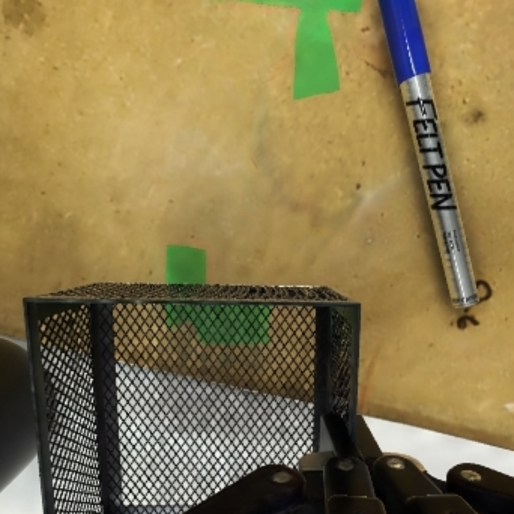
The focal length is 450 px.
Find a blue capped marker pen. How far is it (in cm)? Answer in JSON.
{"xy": [436, 185], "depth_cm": 22.6}
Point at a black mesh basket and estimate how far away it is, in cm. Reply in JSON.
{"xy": [105, 399], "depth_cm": 19.5}
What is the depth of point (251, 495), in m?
0.105
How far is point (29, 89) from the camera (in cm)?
22.5
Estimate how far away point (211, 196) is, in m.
0.237
